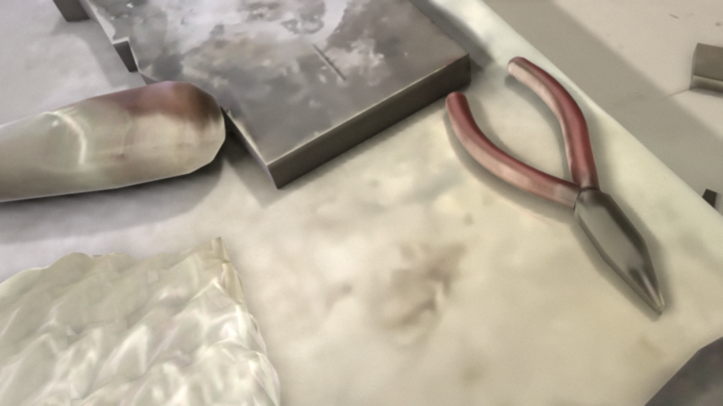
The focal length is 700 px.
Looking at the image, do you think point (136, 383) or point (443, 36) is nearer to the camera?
point (136, 383)

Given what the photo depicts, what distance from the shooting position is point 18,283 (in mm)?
245

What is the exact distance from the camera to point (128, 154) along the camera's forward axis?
0.254 meters

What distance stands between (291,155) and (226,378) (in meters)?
0.086

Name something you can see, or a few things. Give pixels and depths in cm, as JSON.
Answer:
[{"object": "red handled pliers", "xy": [591, 215], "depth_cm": 22.6}]

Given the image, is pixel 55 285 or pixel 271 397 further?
pixel 55 285

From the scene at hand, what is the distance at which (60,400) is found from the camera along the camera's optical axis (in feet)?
0.703

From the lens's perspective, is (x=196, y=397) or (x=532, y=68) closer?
(x=196, y=397)

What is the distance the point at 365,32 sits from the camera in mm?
284

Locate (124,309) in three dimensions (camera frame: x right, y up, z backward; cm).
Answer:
(-7.8, -3.5, -23.1)

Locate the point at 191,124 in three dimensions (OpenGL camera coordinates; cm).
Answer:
(-6.1, 2.8, -25.3)

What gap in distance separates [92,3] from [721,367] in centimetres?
29.7

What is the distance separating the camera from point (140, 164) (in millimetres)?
257

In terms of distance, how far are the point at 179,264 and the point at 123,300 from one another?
0.069 feet

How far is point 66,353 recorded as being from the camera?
0.221 m

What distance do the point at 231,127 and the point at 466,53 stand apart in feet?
0.322

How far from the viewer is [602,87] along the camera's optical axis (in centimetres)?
40.7

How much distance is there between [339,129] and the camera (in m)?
0.259
